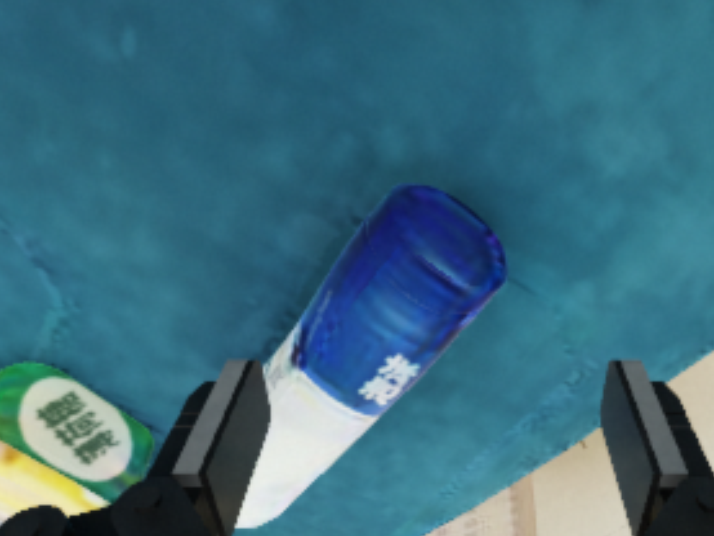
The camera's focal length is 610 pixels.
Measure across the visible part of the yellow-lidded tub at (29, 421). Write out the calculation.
Physical size ≈ 4.2 cm
Opposite edges: (31, 458), (58, 369)
Apparent size = sqrt((58 - 31)^2 + (458 - 369)^2) = 93 px
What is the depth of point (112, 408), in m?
0.29
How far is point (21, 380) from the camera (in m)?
0.26
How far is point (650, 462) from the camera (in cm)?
11.8
